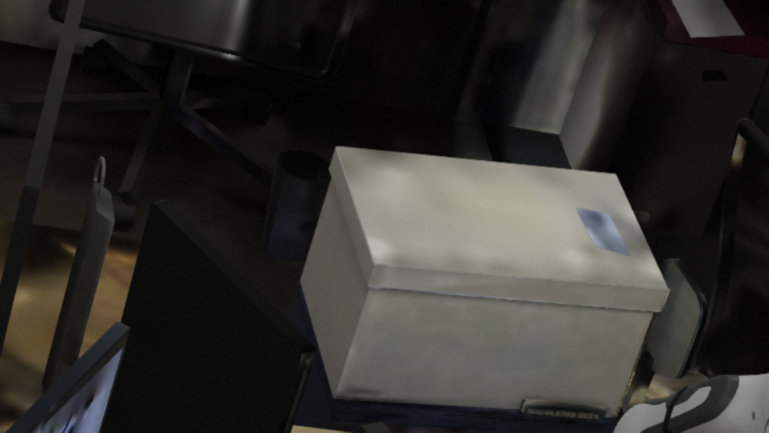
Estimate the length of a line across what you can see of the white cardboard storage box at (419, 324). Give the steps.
Real size: about 52.1 cm
Opposite edges: (301, 276), (620, 406)
Size in the image = sqrt((620 - 301)^2 + (406 - 276)^2) = 344 px
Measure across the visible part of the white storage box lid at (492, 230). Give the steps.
Real size: about 47.7 cm
Opposite edges: (343, 215), (648, 246)
Size in the image = sqrt((648 - 343)^2 + (246 - 215)^2) = 307 px
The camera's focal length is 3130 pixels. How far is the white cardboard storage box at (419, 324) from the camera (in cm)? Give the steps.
Depth = focal length * real size / size in the image = 3130 * 52.1 / 344 = 474.0 cm
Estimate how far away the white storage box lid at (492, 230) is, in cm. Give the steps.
Depth = focal length * real size / size in the image = 3130 * 47.7 / 307 = 486.3 cm
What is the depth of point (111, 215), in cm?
413.6
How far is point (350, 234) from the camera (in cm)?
455.2
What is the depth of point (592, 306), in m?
4.586
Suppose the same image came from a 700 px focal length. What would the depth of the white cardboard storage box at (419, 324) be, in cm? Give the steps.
Depth = focal length * real size / size in the image = 700 * 52.1 / 344 = 106.0 cm
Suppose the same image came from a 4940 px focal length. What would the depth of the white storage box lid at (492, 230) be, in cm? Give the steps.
Depth = focal length * real size / size in the image = 4940 * 47.7 / 307 = 767.6 cm
